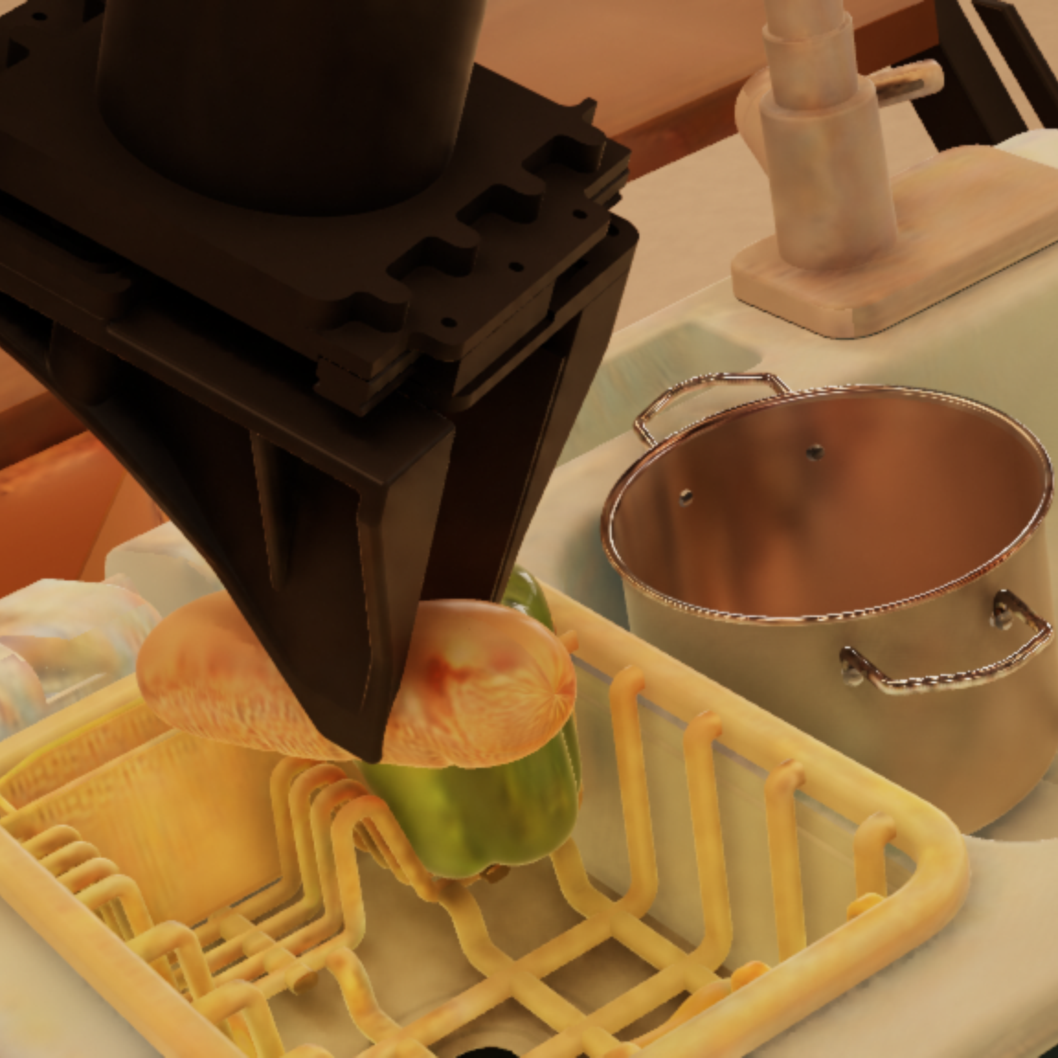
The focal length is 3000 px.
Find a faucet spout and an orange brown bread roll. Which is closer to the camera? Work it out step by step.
Faucet spout: pixel (779, 105), depth ~ 72.0 cm
Orange brown bread roll: pixel (456, 697), depth ~ 49.2 cm
Compare the depths: 49.2 < 72.0
Closer: orange brown bread roll
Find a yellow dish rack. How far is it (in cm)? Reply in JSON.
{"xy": [206, 825], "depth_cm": 61.6}
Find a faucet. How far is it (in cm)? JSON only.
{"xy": [945, 237], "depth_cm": 73.4}
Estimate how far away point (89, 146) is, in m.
0.45
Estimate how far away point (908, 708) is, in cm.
61.0
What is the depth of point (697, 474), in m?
0.68
